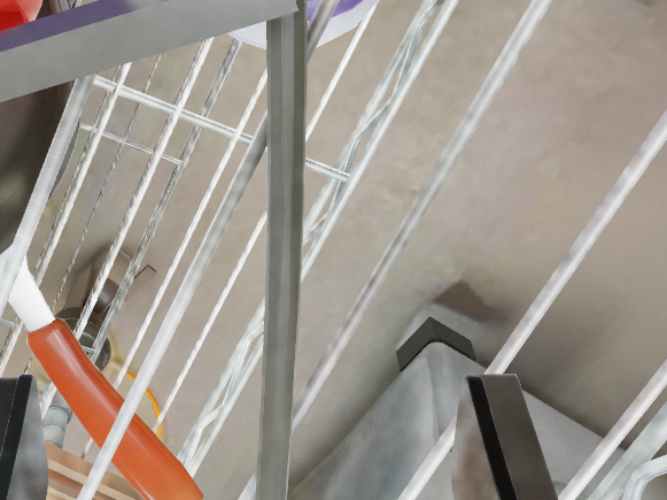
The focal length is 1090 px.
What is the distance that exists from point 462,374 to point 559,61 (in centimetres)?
39.0

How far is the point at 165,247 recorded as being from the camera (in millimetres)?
1341

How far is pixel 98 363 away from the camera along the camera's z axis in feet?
4.040

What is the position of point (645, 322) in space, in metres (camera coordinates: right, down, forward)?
(0.406, 0.094, 1.465)

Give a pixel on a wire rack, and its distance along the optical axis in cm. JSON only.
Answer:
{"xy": [94, 325], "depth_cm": 122.0}

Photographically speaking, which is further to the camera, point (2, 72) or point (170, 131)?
point (170, 131)

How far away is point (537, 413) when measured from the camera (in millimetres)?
1412

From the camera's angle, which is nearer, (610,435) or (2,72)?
(2,72)

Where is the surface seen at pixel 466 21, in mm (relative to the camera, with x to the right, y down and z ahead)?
(146, -253, 1220)

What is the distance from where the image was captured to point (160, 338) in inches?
7.67

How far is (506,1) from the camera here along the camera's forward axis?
1.212 meters

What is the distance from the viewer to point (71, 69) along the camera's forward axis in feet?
0.497

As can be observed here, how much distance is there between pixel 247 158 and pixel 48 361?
35.7cm

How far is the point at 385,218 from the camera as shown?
4.417 feet

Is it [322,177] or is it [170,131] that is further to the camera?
[322,177]

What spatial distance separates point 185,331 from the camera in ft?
4.631

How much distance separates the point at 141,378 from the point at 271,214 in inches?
1.82

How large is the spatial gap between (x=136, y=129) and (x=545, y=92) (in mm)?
474
